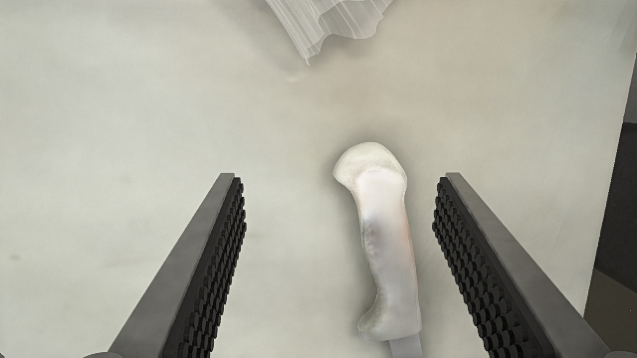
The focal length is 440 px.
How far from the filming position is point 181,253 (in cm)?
10.2

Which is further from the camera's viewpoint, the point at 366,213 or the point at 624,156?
the point at 624,156

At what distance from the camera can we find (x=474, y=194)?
5.05 inches

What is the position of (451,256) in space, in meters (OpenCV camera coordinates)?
(0.039, 0.023, 0.130)

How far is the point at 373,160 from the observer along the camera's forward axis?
0.250 meters

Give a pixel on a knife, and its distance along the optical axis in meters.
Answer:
(395, 304), 0.275 meters

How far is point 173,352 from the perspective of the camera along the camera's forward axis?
0.252 feet

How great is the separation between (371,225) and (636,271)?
0.811 ft

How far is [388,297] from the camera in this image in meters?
0.274

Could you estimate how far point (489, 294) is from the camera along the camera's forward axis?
99 millimetres

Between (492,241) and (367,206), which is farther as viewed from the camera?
(367,206)

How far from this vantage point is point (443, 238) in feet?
0.454

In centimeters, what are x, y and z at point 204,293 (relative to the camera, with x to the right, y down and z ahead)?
(-2.4, 2.4, 9.3)

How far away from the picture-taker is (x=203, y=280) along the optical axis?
97 millimetres

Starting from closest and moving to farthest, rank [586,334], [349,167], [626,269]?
[586,334] < [349,167] < [626,269]

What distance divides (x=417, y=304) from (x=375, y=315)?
0.089 ft

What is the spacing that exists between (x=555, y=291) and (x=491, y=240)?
20 mm

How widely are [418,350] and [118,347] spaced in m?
0.256
